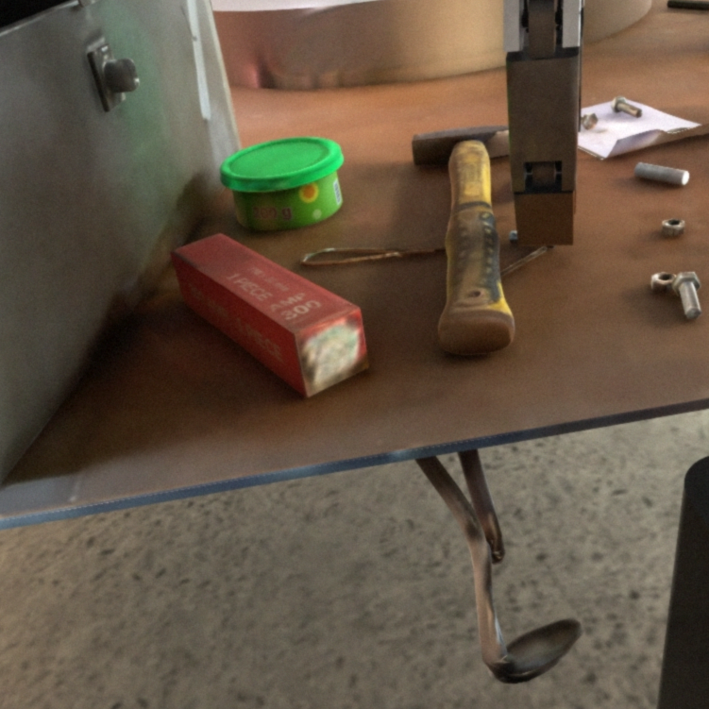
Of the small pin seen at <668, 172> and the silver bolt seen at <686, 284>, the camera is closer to the silver bolt.
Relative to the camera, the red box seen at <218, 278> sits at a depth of 448mm.
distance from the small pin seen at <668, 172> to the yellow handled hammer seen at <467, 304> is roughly 249mm
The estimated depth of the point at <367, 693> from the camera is 1050mm.
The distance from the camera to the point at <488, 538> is 371mm.
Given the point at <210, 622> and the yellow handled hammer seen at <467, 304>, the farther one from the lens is the point at <210, 622>.
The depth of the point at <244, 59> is 981mm.
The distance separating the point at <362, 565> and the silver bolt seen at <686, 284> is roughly 911mm.
